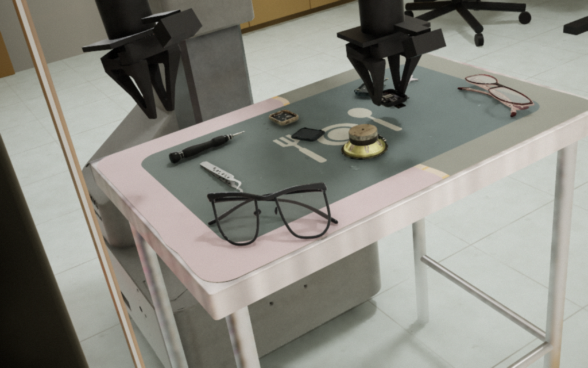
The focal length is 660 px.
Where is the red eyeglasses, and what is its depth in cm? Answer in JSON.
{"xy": [523, 102], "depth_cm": 86.5}
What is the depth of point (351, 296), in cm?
138.9
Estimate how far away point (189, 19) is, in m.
0.694
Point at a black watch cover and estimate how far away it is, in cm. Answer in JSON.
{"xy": [305, 135], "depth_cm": 89.8}
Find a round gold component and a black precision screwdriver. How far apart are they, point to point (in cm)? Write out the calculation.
Round gold component: at (367, 148), depth ≈ 81.8 cm
Black precision screwdriver: at (219, 140), depth ≈ 90.2 cm
Difference in the image plane ≈ 19.5 cm
Depth difference = 90.2 - 81.8 = 8.4 cm
Straight-line distance = √(difference in the image plane² + depth difference²) = √(19.5² + 8.4²) = 21.2 cm
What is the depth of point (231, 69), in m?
1.193
